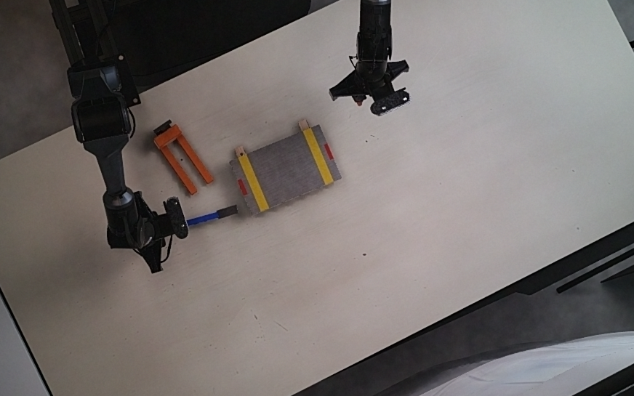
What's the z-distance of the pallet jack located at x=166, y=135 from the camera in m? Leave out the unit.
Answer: 2.88
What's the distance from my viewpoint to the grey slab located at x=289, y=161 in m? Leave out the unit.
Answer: 2.89
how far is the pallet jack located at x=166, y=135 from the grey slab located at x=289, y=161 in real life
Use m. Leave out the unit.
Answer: 0.26
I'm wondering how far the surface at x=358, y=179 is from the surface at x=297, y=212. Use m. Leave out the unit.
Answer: 0.15
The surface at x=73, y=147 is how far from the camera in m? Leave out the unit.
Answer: 2.90
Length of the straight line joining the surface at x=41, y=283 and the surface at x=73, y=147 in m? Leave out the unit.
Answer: 0.29
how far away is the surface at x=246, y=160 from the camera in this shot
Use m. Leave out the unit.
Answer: 2.88
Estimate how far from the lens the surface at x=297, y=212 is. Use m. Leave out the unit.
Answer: 2.92
